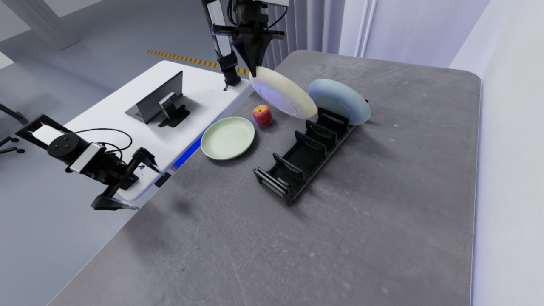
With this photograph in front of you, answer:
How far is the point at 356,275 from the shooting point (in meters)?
0.380

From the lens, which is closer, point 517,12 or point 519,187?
point 519,187

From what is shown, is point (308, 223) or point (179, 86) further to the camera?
point (179, 86)

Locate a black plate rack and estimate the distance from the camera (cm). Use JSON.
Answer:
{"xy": [316, 146], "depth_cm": 57.0}

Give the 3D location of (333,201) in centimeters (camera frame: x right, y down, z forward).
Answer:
(15.9, 12.6, 47.6)

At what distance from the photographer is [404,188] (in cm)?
46.6

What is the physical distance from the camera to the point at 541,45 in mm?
437

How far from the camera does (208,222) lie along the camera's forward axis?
0.498 meters

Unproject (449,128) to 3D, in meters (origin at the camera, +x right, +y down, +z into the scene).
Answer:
(0.530, -0.073, 0.547)

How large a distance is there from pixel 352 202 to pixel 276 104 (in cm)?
32.8

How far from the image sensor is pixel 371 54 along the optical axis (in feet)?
4.625

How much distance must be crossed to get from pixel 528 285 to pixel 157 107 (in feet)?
3.499

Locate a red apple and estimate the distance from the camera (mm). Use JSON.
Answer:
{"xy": [264, 119], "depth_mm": 634}

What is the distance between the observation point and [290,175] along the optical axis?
0.533 meters

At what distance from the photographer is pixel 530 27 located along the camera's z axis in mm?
509

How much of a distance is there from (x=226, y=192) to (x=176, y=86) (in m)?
0.539

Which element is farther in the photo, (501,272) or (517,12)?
(517,12)

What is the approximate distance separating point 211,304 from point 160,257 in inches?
7.10

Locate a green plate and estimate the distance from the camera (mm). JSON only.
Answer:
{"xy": [235, 136], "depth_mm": 669}

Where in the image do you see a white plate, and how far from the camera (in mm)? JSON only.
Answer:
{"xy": [296, 96], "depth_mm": 391}

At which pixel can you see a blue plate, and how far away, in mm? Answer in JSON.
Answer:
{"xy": [321, 92], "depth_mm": 494}

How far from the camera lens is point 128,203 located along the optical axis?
44.3cm
